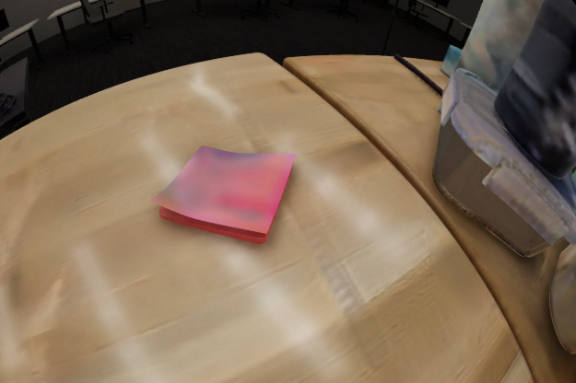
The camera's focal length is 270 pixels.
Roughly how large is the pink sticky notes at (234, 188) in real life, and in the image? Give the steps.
True size ≈ 6.3 cm
Edges: (178, 174), (281, 200)
Size in the image = √((281 − 178)² + (200 − 174)²) = 106 px
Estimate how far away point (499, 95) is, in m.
0.128
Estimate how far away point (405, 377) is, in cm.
10.7
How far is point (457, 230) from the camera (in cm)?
15.9
